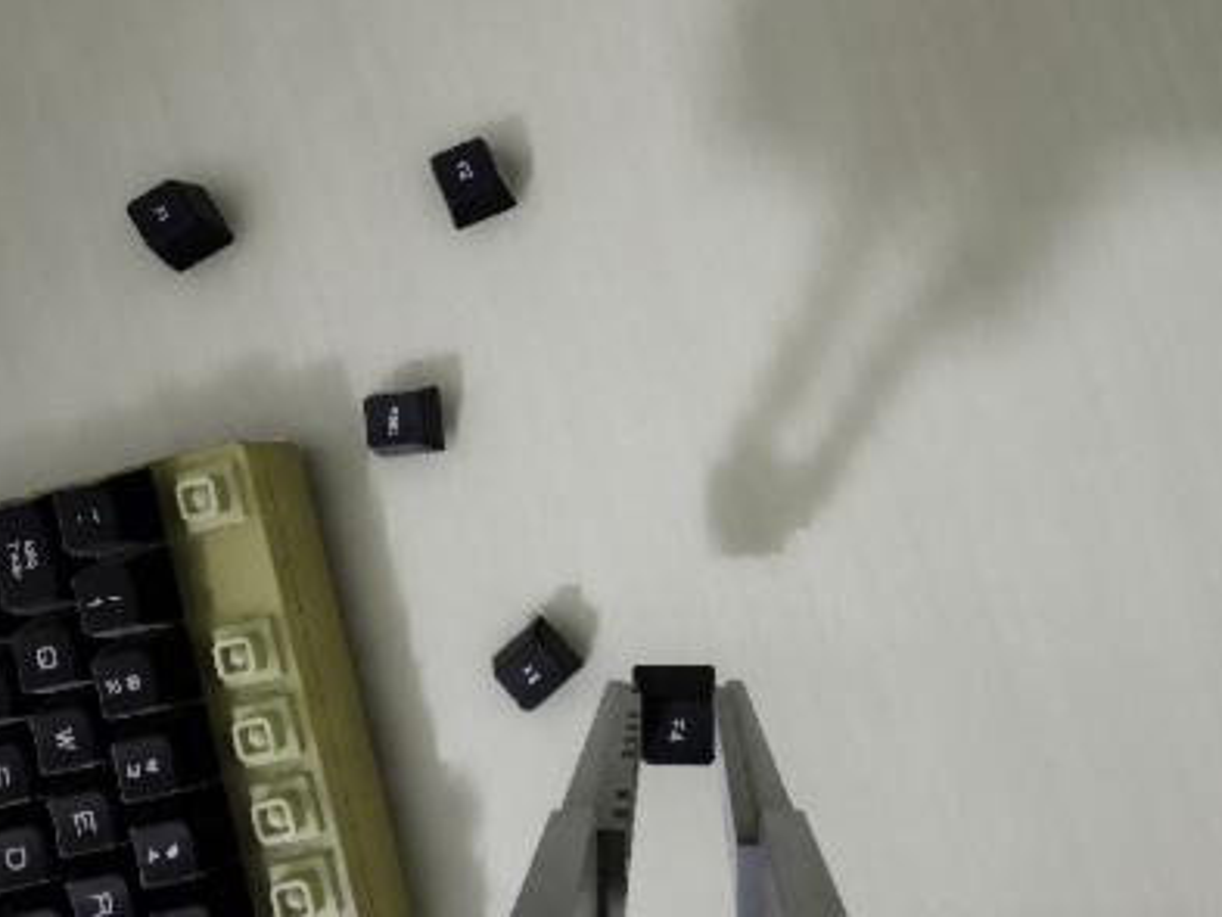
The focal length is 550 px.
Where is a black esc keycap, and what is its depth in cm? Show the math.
Position in the image: (396, 414)
Endpoints: (400, 388), (407, 456)
Apparent span = √((407 - 400)² + (456 - 388)²) = 68 px
Real span ≈ 1.7 cm
Distance from the camera = focal length · real span / apparent span = 550 · 1.7 / 68 = 13.8 cm
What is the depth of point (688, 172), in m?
0.15
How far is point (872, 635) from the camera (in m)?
0.15
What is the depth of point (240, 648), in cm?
12.7
